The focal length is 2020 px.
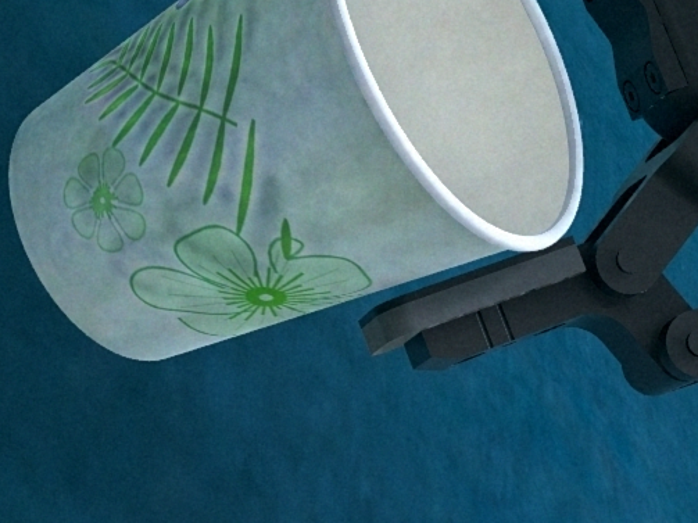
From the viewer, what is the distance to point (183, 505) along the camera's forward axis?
0.453 metres

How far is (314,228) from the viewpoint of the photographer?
1.079 feet

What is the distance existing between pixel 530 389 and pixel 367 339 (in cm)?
25.6

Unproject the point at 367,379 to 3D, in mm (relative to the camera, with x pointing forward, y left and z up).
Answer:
(537, -5, -31)

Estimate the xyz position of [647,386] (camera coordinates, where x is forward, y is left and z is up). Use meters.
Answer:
(0.371, -0.055, -0.023)

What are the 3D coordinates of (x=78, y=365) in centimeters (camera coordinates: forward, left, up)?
(44.2, 5.9, -2.3)

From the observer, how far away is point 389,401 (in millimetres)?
542

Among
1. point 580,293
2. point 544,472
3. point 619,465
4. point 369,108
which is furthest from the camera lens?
point 619,465

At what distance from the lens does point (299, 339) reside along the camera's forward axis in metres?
0.518

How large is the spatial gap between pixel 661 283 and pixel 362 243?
63 millimetres

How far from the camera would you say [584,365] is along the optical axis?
648mm

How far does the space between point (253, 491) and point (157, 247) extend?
0.145 metres

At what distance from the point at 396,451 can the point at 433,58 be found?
0.180 meters

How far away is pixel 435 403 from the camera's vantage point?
0.562 metres

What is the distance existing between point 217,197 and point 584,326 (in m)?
0.078

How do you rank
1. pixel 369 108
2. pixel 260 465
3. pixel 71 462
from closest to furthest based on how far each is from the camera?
1. pixel 369 108
2. pixel 71 462
3. pixel 260 465

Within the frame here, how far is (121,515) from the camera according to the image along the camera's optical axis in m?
0.435

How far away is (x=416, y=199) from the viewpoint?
31.8 centimetres

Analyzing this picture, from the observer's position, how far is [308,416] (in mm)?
508

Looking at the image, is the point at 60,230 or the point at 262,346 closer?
the point at 60,230

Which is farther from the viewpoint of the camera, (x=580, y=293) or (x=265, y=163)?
(x=580, y=293)

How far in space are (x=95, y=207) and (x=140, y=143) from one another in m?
0.016

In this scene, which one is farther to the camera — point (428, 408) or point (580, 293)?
point (428, 408)
